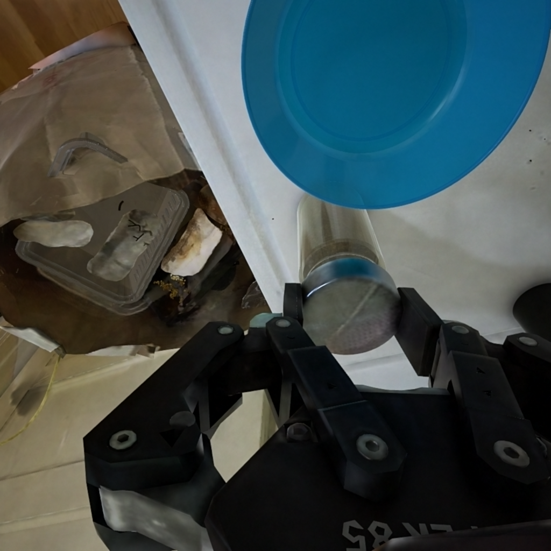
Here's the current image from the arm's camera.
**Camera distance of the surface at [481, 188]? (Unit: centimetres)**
It's about 22.7 centimetres away.

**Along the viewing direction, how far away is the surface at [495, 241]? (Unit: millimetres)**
Maybe 249 millimetres.

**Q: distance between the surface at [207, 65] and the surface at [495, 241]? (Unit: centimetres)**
Just about 21.0 centimetres.

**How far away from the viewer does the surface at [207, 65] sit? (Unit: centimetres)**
19.4 centimetres, roughly.

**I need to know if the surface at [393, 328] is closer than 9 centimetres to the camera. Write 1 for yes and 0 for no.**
0

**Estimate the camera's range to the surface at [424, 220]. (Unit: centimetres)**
24.1 centimetres from the camera.

